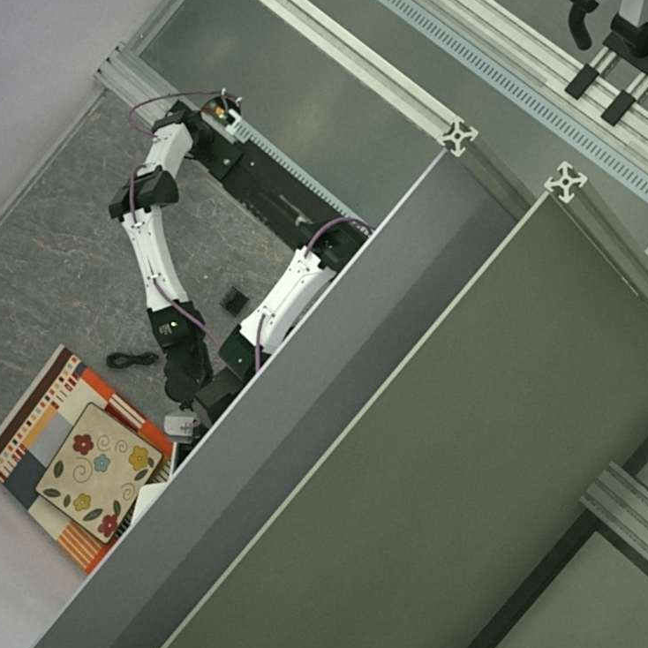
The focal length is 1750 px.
Operator: Tell me the distance from the viewpoint to pixel 396,530. Give it in metres.
Robot: 2.52 m
Operator: I need to know: is pixel 122,531 over 1.5 m from the camera?
Robot: yes
Operator: Judge whether pixel 327,241 lies more than 2 m away from the camera.
Robot: yes
Operator: Quick one: depth of the black bundled cord near 145,357, in metres?
Robot: 3.40 m
Operator: Tell me if the beige square plate near 72,480 is nearer to the camera than 5 m.
Robot: yes
Operator: What is the direct line distance between the beige square plate near 72,480 and the black bundled cord near 145,357, in metres?
Robot: 0.28 m
Operator: Find out if pixel 567,587 is farther than 2 m from the camera
Robot: yes
Operator: Depth-wise, which is further back, pixel 585,106 or pixel 558,323?
Robot: pixel 585,106
